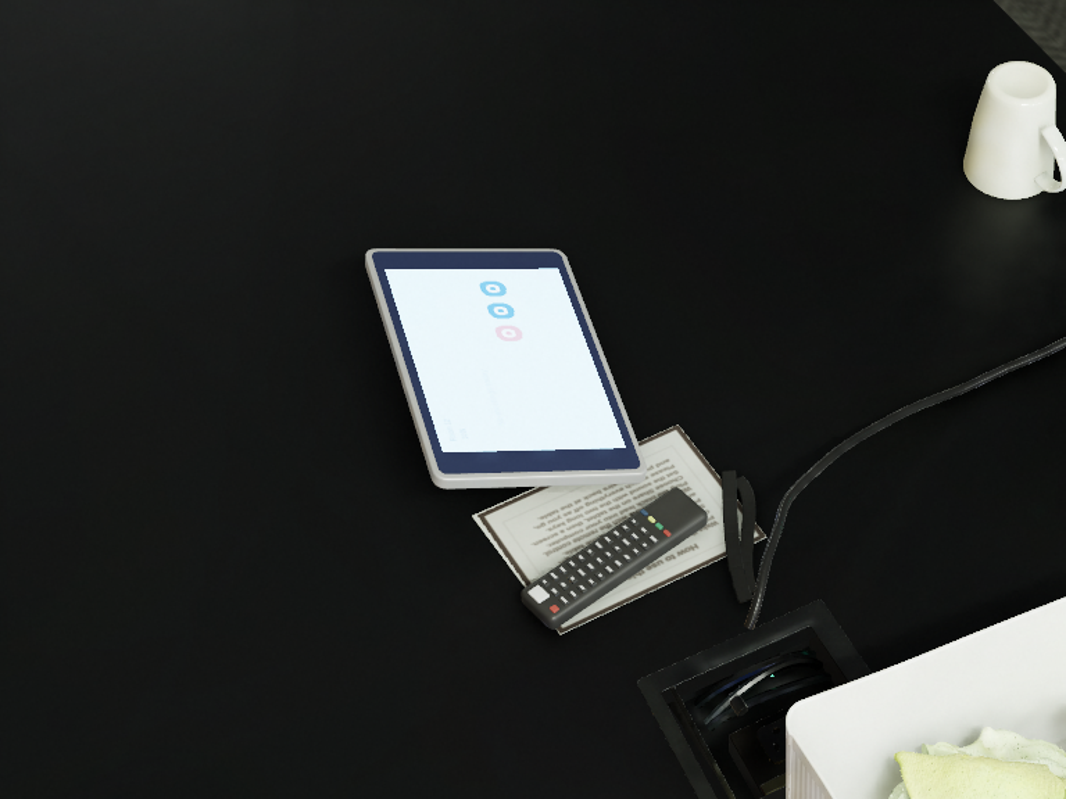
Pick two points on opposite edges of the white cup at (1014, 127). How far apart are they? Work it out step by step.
True size ≈ 12.5 cm
Edge pixels: (1014, 61), (1014, 199)
Apparent size = 199 - 61 = 138 px
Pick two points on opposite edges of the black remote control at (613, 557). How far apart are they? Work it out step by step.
True size ≈ 4.2 cm
Edge pixels: (600, 537), (628, 578)
Apparent size = √((628 - 600)² + (578 - 537)²) = 50 px
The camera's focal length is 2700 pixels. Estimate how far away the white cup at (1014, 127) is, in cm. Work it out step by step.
Depth = focal length · true size / apparent size = 2700 · 12.5 / 138 = 244.6 cm
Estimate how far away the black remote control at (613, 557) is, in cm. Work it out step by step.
Depth = focal length · true size / apparent size = 2700 · 4.2 / 50 = 226.8 cm
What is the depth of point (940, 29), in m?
2.589
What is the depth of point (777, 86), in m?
2.540
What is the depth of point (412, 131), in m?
2.512
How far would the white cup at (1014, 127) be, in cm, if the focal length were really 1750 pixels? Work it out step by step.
Depth = focal length · true size / apparent size = 1750 · 12.5 / 138 = 158.5 cm
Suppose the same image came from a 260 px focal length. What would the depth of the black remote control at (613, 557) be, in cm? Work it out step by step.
Depth = focal length · true size / apparent size = 260 · 4.2 / 50 = 21.8 cm
